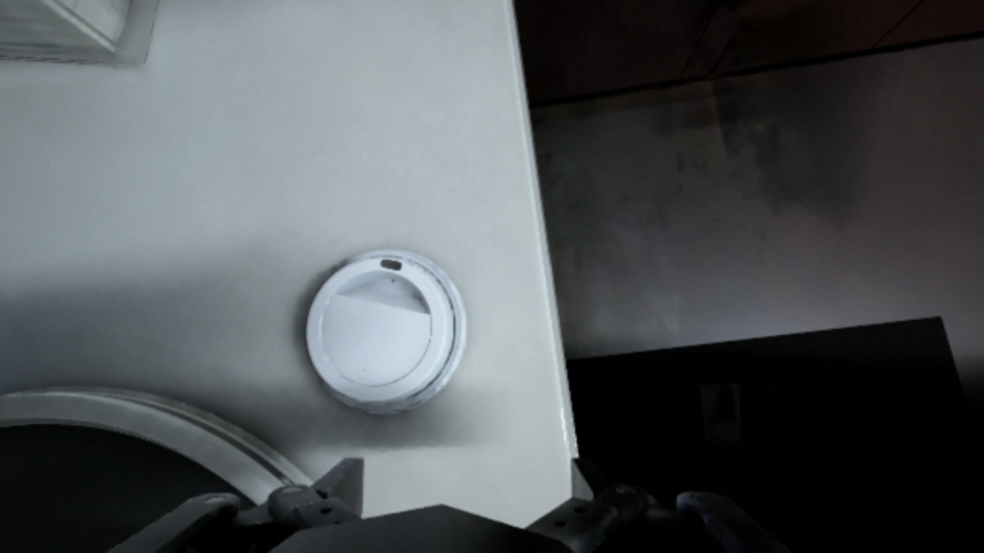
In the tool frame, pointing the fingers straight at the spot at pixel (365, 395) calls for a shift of 5.6 cm to the left and 2.2 cm up.
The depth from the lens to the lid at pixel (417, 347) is 24.4 cm.
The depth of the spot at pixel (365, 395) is 24.2 cm.
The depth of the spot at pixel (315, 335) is 24.9 cm.
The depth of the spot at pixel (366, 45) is 29.8 cm.
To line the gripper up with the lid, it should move 3.0 cm to the left and 4.6 cm up.
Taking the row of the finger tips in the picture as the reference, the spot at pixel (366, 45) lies above it.
